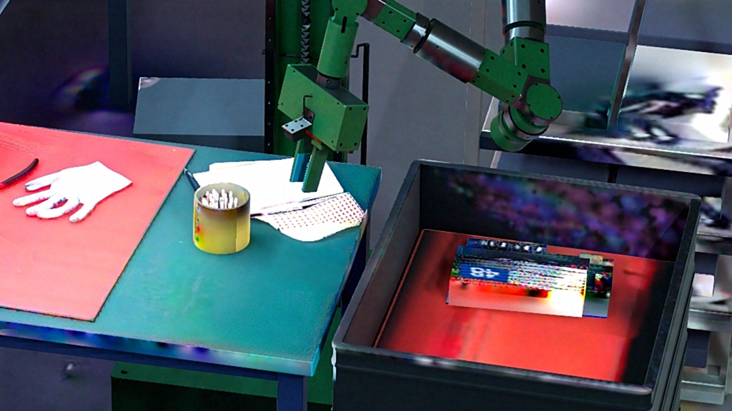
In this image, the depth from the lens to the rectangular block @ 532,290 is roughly 4.33 meters.
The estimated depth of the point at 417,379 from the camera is 4.07 meters.
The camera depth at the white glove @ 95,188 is 4.47 meters.
